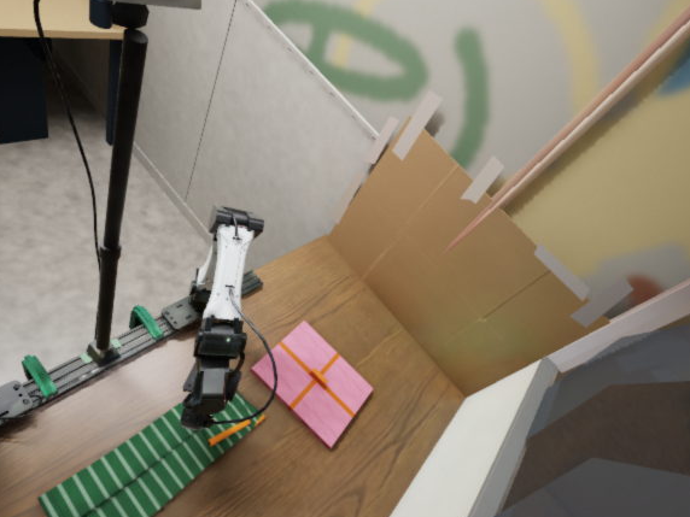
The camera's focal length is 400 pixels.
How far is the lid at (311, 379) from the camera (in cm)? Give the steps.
Real size ≈ 30.6 cm
Endpoints: (276, 344), (350, 419)
Size in the image = √((350 - 276)² + (419 - 344)²) = 105 px
Distance from the camera = focal length × real size / size in the image = 400 × 30.6 / 105 = 116.6 cm
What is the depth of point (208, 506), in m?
0.89
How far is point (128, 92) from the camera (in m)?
0.43
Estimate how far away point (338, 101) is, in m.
1.30
